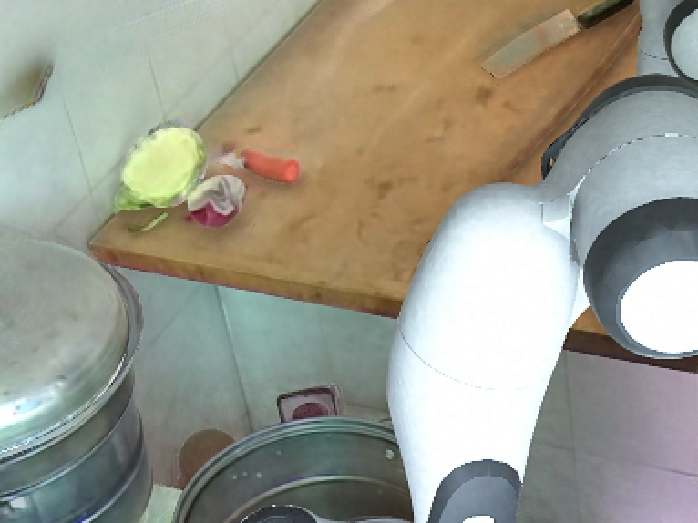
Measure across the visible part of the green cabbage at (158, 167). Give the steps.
Real span ≈ 11.4 cm
Edges: (123, 167), (205, 167)
Span in the image = 205 - 123 = 82 px
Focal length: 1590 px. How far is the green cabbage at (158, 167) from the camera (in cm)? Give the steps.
Distance from the camera = focal length * real span / span in the image = 1590 * 11.4 / 82 = 221.0 cm
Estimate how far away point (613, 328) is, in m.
0.941
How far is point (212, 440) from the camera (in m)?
2.382
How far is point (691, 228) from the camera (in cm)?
90.1
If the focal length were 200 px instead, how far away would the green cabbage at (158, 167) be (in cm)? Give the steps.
Distance from the camera = focal length * real span / span in the image = 200 * 11.4 / 82 = 27.8 cm
